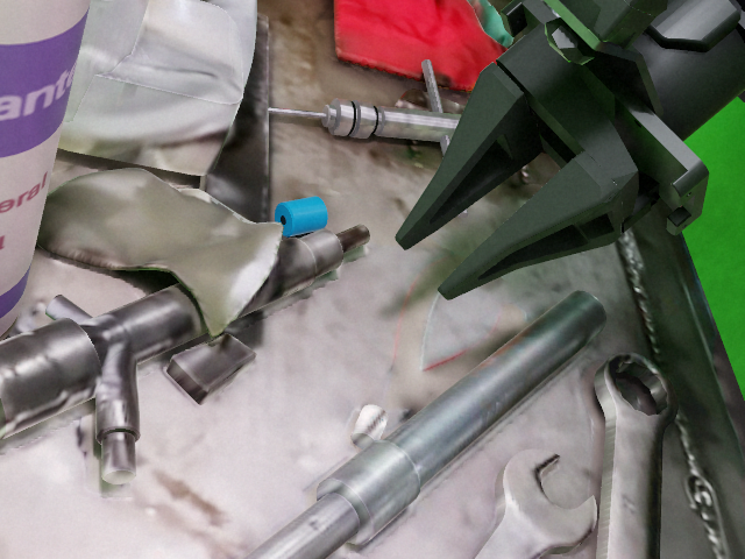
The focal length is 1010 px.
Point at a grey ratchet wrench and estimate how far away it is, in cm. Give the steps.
Location: (427, 447)
Edge pixels: (410, 418), (450, 463)
Span in pixels = √((450 − 410)² + (463 − 418)²) = 60 px
True span ≈ 2.5 cm
Distance from the camera = focal length × true span ÷ span in pixels = 1010 × 2.5 ÷ 60 = 42.1 cm
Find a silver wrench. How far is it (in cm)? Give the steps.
Location: (538, 533)
Edge pixels: (496, 500), (593, 529)
Span in pixels = √((593 − 496)² + (529 − 500)²) = 101 px
True span ≈ 4.5 cm
Distance from the camera = focal length × true span ÷ span in pixels = 1010 × 4.5 ÷ 101 = 45.0 cm
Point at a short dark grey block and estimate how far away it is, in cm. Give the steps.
Location: (217, 355)
Edge pixels: (180, 385), (238, 341)
Span in pixels = √((238 − 180)² + (385 − 341)²) = 73 px
True span ≈ 3.0 cm
Distance from the camera = focal length × true span ÷ span in pixels = 1010 × 3.0 ÷ 73 = 41.5 cm
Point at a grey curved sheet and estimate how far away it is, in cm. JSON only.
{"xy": [175, 232], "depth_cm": 43.8}
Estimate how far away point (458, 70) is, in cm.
61.4
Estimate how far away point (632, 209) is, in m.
0.399
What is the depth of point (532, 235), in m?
0.379
